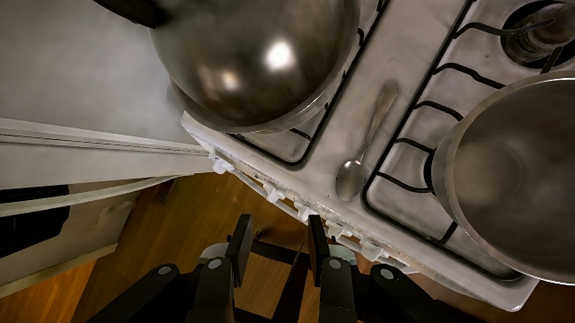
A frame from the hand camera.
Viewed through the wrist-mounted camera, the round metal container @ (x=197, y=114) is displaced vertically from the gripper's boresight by 6 centimeters up.
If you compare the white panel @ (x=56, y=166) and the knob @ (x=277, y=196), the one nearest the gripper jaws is the knob.
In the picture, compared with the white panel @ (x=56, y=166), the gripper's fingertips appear lower.
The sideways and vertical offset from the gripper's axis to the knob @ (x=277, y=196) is 2 centimeters left and 10 centimeters down.
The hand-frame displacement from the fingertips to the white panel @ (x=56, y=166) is 36 centimeters left, 2 centimeters down and 18 centimeters forward.
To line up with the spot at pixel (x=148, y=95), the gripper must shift left.
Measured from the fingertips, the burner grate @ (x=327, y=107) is 23 centimeters away.
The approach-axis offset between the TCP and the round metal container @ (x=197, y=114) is 11 centimeters.
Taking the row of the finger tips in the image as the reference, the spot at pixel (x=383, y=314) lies below it.
